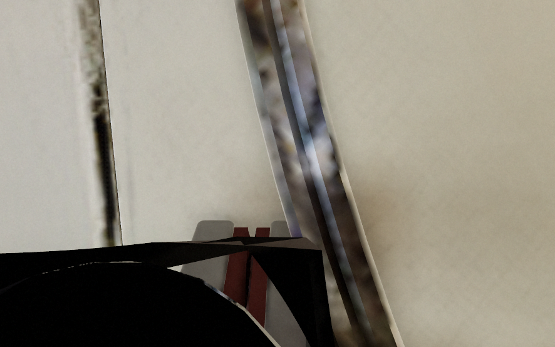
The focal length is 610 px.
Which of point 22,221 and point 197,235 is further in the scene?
point 22,221

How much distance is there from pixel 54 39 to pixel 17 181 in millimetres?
27

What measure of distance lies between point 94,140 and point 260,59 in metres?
0.05

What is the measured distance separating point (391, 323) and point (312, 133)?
0.02 m

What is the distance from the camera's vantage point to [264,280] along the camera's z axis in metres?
0.07

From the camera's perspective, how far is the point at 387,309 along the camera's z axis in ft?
0.22

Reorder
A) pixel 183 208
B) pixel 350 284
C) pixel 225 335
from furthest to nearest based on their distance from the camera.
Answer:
pixel 183 208 > pixel 350 284 > pixel 225 335

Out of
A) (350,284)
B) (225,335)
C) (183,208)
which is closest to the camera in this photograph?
(225,335)

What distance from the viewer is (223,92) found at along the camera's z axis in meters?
0.11

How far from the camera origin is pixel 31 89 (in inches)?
4.37

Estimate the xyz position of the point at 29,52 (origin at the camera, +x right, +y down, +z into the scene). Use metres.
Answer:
(-0.045, -0.022, 0.111)

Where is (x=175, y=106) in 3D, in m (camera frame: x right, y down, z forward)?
(-0.019, -0.012, 0.110)

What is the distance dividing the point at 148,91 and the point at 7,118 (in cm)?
2.6

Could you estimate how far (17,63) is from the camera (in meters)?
0.11

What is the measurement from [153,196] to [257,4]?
0.168 ft

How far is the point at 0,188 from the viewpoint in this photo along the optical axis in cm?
11.1

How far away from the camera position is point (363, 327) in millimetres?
67

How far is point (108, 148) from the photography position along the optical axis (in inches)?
4.35

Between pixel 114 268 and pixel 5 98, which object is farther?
pixel 5 98

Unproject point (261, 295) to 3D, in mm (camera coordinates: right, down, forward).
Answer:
(-2, 15, 72)

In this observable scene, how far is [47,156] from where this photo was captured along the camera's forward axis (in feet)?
0.36

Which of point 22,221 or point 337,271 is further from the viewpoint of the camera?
point 22,221

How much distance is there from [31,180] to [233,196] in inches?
1.44
